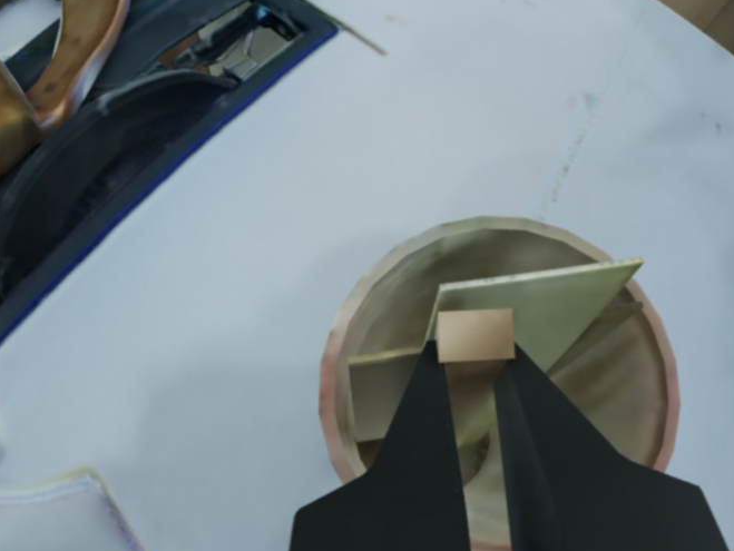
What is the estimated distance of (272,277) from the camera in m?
0.243

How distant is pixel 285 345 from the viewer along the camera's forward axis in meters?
0.233

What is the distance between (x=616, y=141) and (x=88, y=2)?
297 millimetres

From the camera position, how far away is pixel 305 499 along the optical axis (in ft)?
0.699

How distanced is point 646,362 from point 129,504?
19.5 cm

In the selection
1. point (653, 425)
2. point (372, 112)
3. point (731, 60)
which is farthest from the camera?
point (731, 60)

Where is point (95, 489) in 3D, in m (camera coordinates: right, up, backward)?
(-0.111, -0.088, -0.211)

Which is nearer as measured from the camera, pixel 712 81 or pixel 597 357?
pixel 597 357

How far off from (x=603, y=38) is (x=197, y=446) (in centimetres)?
29.6

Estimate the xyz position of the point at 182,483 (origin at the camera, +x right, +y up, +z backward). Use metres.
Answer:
(-0.073, -0.083, -0.213)

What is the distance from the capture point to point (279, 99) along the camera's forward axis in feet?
0.895

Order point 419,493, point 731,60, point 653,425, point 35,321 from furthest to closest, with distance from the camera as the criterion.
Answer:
point 731,60
point 35,321
point 653,425
point 419,493

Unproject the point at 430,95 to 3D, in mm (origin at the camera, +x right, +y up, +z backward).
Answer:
(31, 89, -276)

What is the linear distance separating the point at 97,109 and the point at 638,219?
25.2cm

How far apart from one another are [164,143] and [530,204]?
0.585 feet

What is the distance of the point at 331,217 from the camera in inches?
9.93

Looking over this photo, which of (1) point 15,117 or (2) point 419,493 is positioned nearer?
(2) point 419,493

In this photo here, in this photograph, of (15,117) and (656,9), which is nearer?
(15,117)

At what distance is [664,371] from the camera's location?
11.3cm

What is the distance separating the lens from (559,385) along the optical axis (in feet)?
0.528

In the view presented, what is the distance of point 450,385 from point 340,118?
0.216 metres

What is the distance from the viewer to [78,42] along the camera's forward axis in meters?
0.268

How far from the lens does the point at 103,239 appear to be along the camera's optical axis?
0.808ft
